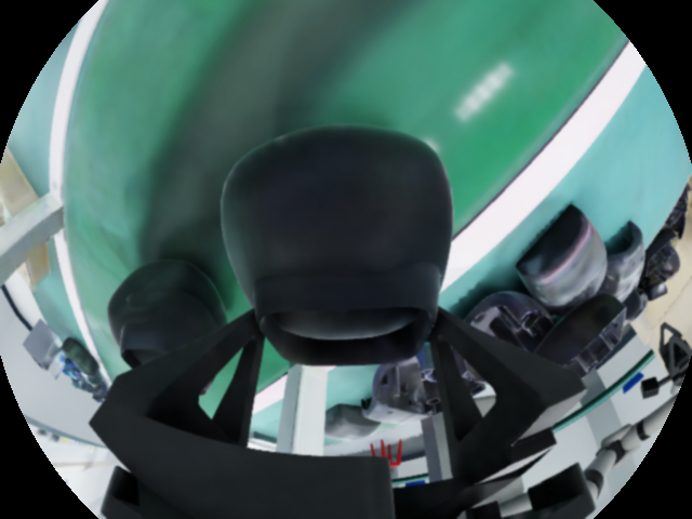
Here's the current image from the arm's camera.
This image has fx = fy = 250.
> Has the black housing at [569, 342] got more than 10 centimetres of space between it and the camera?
yes
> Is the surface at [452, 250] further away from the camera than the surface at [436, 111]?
yes
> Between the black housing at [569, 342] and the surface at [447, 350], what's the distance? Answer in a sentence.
Taking depth into account, the black housing at [569, 342] and the surface at [447, 350] are 18.5 centimetres apart.
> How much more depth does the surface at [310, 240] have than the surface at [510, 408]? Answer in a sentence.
Relative to the surface at [510, 408], the surface at [310, 240] is further back by 3.6 centimetres.
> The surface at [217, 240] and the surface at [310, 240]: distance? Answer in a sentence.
The direct distance between the surface at [217, 240] and the surface at [310, 240] works out to 15.6 centimetres.
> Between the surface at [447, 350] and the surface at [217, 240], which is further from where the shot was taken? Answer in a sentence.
Of the surface at [217, 240] and the surface at [447, 350], the one sitting further away is the surface at [217, 240].
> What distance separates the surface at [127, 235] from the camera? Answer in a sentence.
The surface at [127, 235] is at a depth of 19.2 centimetres.
